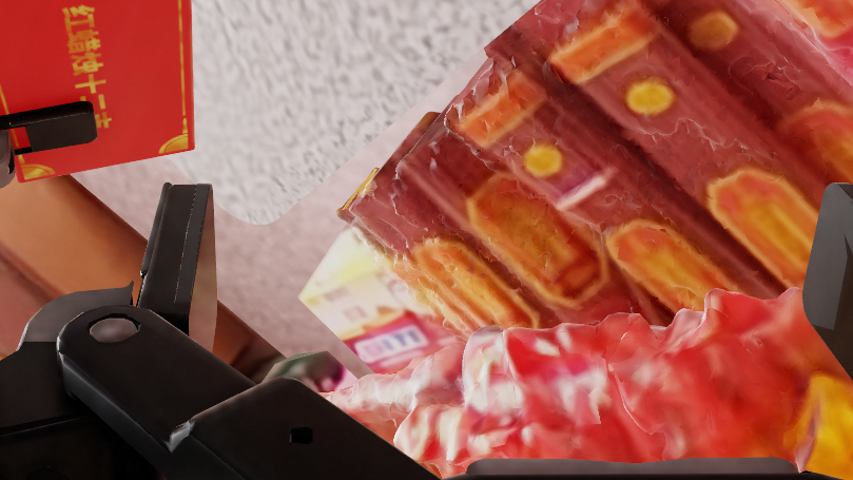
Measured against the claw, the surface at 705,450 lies right.
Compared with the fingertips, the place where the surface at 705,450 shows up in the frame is lower.
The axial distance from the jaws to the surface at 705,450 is 28.5 cm.
